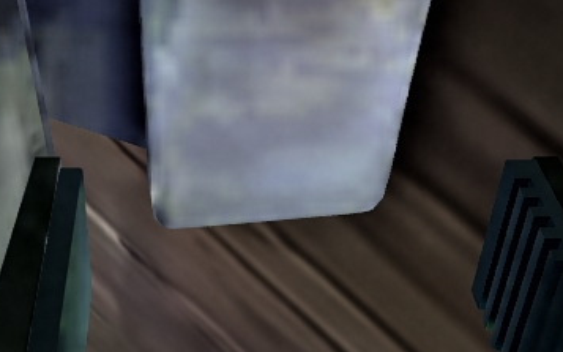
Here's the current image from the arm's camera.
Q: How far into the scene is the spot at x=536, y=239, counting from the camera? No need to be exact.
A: approximately 11 cm
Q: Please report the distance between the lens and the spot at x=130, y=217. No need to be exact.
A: approximately 31 cm
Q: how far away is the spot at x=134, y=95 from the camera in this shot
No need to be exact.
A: approximately 20 cm
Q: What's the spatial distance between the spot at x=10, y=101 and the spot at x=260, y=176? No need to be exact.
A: approximately 6 cm
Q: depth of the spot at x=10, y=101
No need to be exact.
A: approximately 15 cm
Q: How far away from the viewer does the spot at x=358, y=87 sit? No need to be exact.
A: approximately 18 cm
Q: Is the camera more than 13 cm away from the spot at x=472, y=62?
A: yes
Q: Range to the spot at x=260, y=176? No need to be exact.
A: approximately 19 cm
